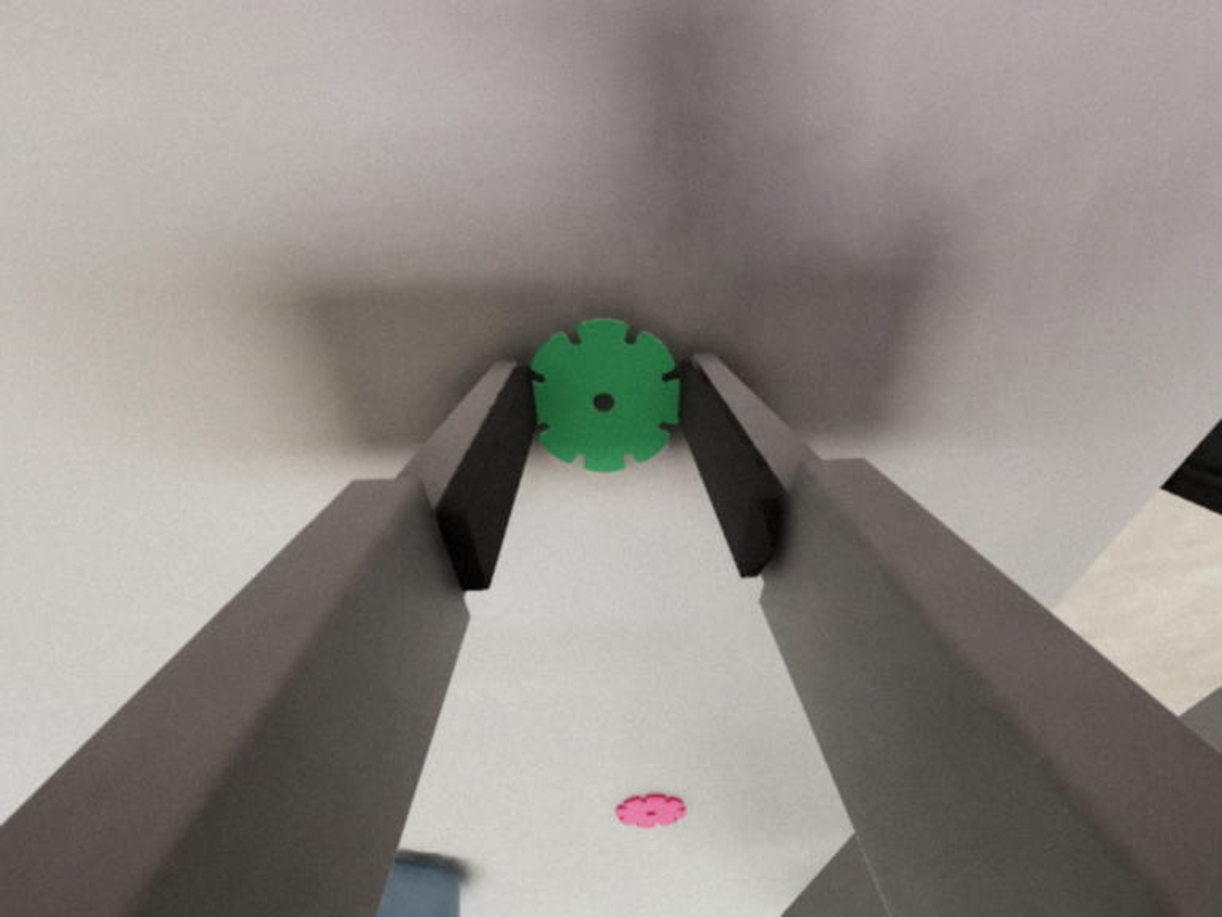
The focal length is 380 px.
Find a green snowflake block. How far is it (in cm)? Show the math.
Location: (578, 390)
Opposite edges: (601, 318), (612, 471)
Span in the image = √((612 − 601)² + (471 − 318)²) = 153 px
Actual span ≈ 3.3 cm
Depth = focal length × actual span / span in the image = 380 × 3.3 / 153 = 8.2 cm
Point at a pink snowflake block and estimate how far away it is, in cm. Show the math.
Location: (643, 815)
Opposite edges: (616, 815), (685, 805)
Span in the image = √((685 − 616)² + (815 − 805)²) = 70 px
Actual span ≈ 3.3 cm
Depth = focal length × actual span / span in the image = 380 × 3.3 / 70 = 17.9 cm
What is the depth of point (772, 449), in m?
0.046
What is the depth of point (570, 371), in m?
0.077
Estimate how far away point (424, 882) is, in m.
0.200
